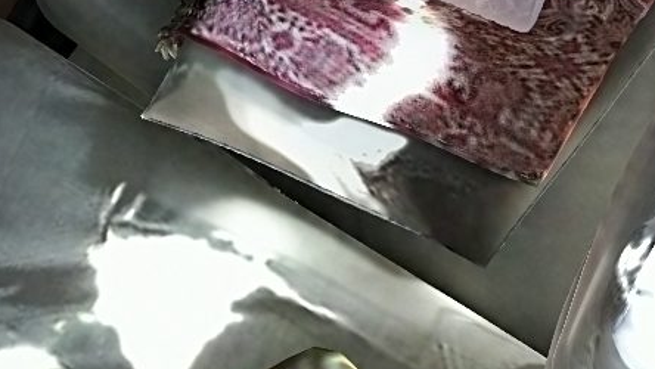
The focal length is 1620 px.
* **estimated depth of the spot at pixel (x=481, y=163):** 1.33 m
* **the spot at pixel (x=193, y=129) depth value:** 1.41 m
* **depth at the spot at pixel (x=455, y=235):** 1.34 m
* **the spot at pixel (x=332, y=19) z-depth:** 1.35 m
